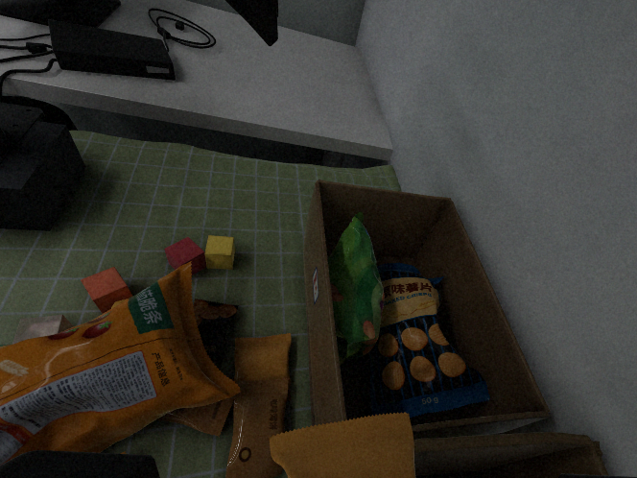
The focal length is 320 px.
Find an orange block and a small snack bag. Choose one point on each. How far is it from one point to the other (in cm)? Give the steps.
Orange block: at (100, 289), depth ~ 37.4 cm
Small snack bag: at (264, 349), depth ~ 40.7 cm
Gap across the image ~ 19.9 cm
Depth gap = 40.7 - 37.4 = 3.3 cm
Total distance = sqrt(gap across the image**2 + depth gap**2) = sqrt(19.9**2 + 3.3**2) = 20.2 cm
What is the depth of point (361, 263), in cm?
40.0
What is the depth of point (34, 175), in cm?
40.2
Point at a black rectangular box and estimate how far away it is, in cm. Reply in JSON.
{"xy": [129, 54], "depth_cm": 64.2}
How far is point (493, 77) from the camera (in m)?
0.434
